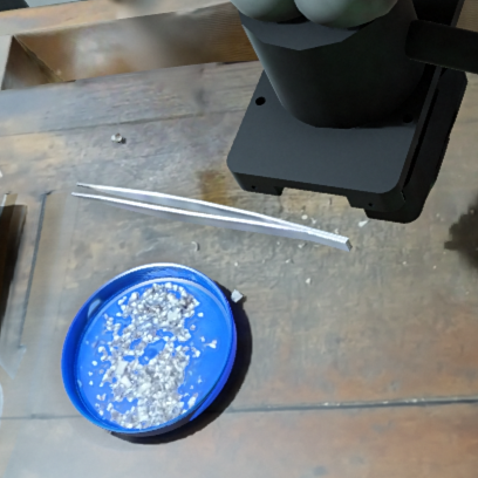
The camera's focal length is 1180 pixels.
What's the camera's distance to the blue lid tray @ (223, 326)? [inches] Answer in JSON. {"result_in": 21.3}
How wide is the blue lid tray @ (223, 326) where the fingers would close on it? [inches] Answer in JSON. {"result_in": 3.3}
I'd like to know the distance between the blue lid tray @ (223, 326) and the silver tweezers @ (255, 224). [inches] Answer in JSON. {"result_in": 2.0}
